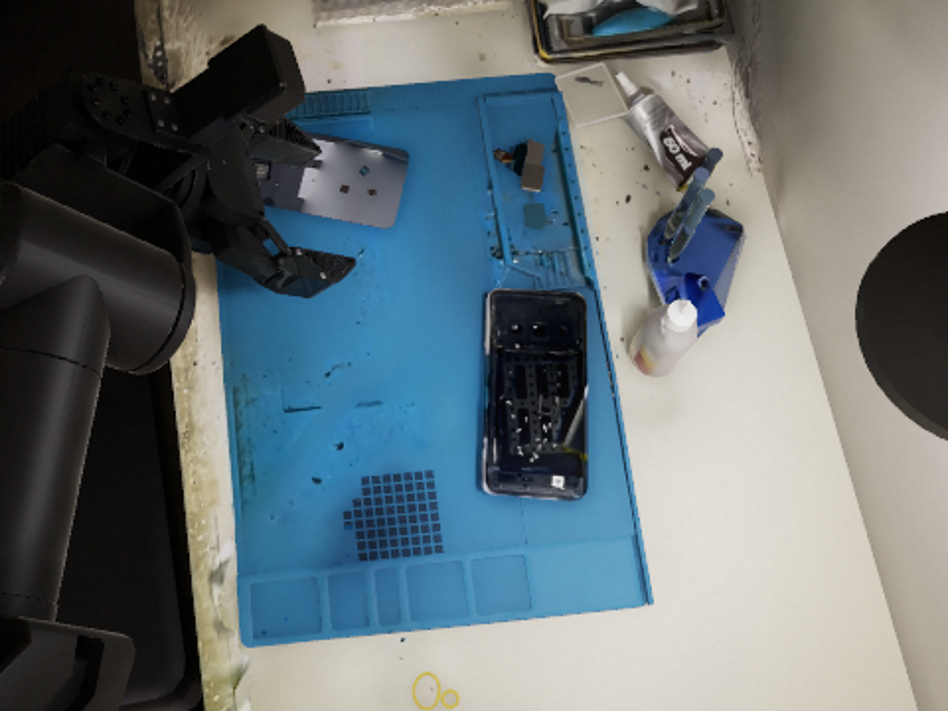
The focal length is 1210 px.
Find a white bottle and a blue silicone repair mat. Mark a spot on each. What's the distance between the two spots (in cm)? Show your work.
White bottle: pixel (662, 342), depth ≈ 86.1 cm
Blue silicone repair mat: pixel (352, 544), depth ≈ 86.9 cm
Difference across the image ≈ 26.4 cm
Depth difference = 86.9 - 86.1 = 0.8 cm
Total distance = sqrt(difference across the image^2 + depth difference^2) = sqrt(26.4^2 + 0.8^2) = 26.4 cm
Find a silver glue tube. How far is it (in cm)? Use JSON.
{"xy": [680, 141], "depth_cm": 97.7}
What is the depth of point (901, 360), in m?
0.474
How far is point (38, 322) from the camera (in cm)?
62.0
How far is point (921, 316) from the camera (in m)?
0.474
